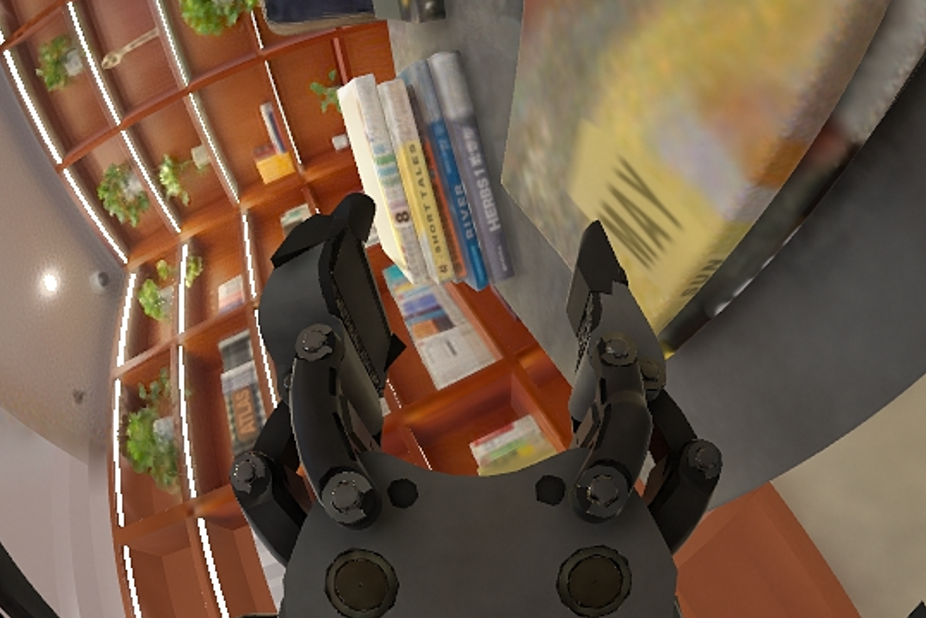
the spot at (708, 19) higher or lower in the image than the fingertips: higher
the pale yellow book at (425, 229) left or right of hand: left
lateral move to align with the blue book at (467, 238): left: 0.5 centimeters
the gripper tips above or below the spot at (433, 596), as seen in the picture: above
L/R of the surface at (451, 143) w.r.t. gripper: left
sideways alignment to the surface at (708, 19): right: 7.0 centimeters
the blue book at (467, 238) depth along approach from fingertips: 19.6 centimeters
